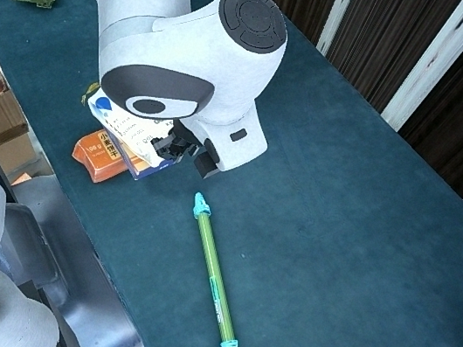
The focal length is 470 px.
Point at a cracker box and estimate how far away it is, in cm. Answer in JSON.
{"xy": [100, 164], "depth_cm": 91.9}
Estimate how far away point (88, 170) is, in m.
0.948
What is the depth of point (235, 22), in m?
0.403
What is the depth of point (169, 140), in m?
0.631
